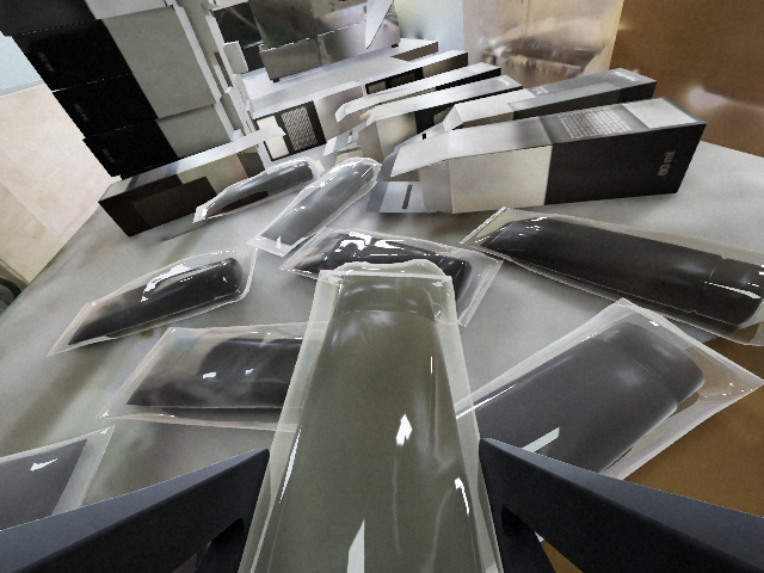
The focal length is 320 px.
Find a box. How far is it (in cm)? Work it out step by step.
Position in the image: (235, 162)
Edges: (108, 215), (261, 157)
Size in the image = √((261 - 108)² + (215 - 157)²) = 164 px
Physical size ≈ 19.0 cm
Distance from the camera = focal length · physical size / size in the image = 320 · 19.0 / 164 = 37.1 cm
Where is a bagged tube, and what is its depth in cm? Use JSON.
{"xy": [624, 254], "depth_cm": 17.4}
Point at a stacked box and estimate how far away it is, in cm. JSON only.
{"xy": [94, 115], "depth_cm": 39.0}
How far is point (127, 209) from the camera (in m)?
0.385
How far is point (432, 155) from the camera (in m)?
0.267
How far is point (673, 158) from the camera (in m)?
0.224
